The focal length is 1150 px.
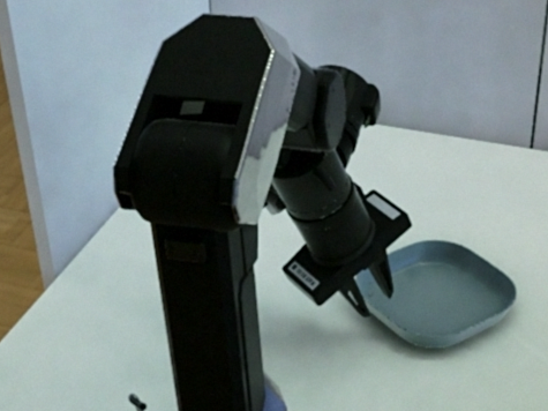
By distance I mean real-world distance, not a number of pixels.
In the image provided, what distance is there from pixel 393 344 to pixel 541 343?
133 mm

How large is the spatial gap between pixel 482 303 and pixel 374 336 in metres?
0.114

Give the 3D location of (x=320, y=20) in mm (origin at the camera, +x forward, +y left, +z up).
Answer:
(1350, -54, 216)

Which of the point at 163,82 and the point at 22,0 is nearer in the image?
the point at 163,82

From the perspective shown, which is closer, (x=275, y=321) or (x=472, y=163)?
(x=275, y=321)

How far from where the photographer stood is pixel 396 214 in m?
0.975

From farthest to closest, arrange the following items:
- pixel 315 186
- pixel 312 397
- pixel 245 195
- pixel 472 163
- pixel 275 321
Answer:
pixel 472 163, pixel 275 321, pixel 312 397, pixel 315 186, pixel 245 195

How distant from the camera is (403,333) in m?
1.038

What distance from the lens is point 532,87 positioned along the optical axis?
4.254 ft

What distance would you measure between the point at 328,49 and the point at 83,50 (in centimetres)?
34.7

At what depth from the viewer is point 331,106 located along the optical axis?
2.731 ft

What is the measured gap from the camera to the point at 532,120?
1.318 meters

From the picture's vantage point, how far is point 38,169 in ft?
3.579

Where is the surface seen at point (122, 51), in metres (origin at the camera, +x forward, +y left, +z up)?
(1.208, 0.159, 0.162)

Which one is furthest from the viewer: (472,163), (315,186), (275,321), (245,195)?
(472,163)

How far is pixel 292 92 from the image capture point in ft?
2.390

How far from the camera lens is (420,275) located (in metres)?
1.131

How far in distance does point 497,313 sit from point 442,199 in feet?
0.666

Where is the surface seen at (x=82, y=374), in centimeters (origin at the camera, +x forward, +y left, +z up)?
(102.6, 17.3, -15.3)

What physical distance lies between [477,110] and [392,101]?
101 mm

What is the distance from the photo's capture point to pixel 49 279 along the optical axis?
45.81 inches

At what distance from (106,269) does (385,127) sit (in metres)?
0.407

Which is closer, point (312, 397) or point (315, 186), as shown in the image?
point (315, 186)
